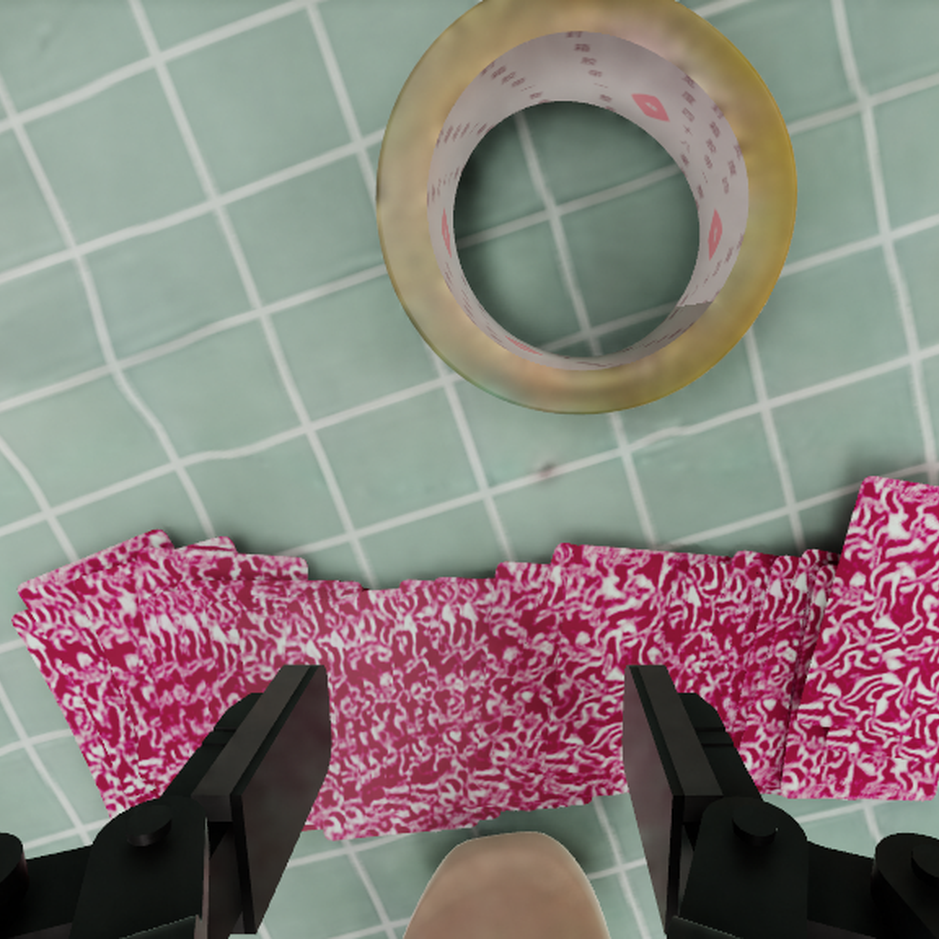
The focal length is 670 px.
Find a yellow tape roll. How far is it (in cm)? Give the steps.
Location: (630, 44)
Endpoints: (375, 207), (796, 207)
Size in pixels = 796 - 375 = 421 px
Actual size ≈ 9.9 cm
Depth = focal length * actual size / size in pixels = 670 * 9.9 / 421 = 15.8 cm
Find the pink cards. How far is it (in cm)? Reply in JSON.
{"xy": [75, 646], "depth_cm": 23.8}
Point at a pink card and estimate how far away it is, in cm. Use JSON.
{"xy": [920, 781], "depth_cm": 23.8}
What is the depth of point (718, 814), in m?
0.08
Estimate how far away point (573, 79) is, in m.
0.18
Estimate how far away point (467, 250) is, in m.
0.21
